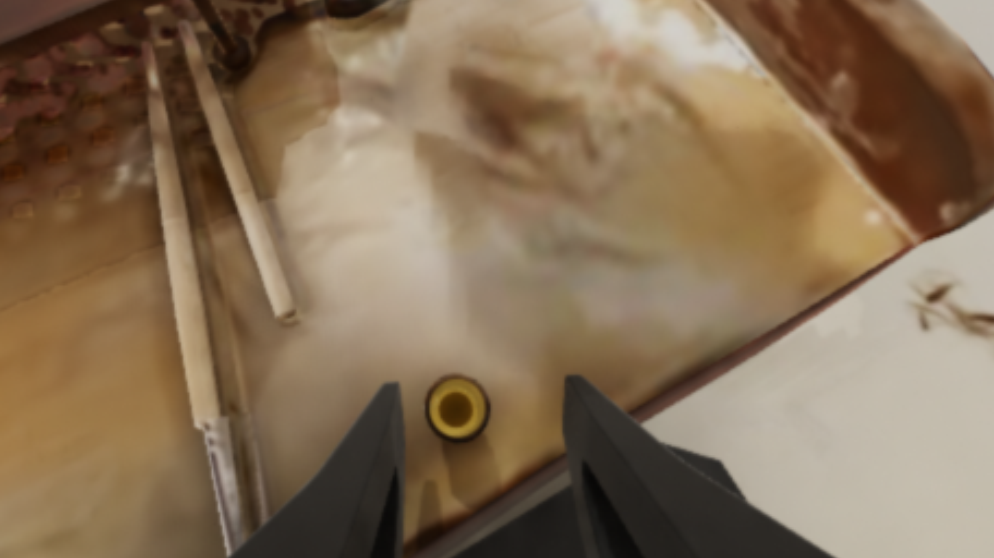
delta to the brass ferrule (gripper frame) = 0 inches to the left, 1 inch down, 1 inch forward
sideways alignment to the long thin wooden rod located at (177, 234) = 3 inches to the left
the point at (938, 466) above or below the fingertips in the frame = below
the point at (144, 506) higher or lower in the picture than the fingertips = lower
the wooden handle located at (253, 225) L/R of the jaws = left
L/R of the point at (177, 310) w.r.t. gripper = left
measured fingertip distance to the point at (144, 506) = 4 inches
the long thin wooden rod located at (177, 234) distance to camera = 6 inches
